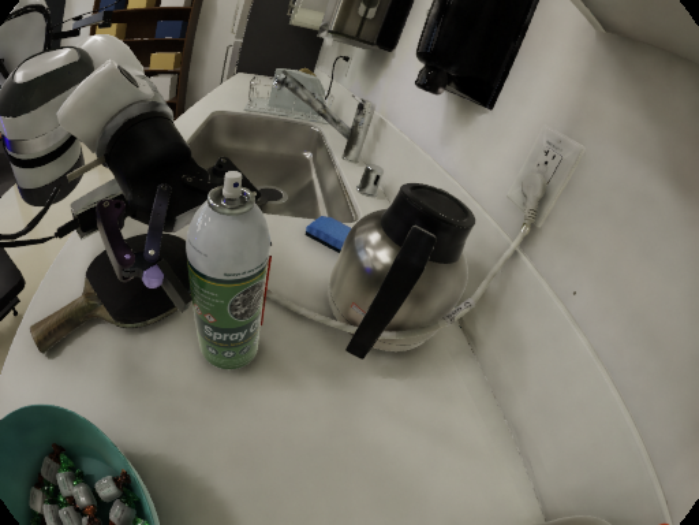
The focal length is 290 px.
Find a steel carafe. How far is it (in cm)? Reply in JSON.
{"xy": [407, 248], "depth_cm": 23.1}
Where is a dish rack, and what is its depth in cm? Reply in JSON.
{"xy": [262, 103], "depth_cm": 110.4}
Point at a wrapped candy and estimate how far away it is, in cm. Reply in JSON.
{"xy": [127, 505], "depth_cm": 12.0}
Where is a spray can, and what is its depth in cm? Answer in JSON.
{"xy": [221, 270], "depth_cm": 17.7}
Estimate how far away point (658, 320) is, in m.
0.156
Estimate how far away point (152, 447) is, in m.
0.177
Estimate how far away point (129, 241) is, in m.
0.326
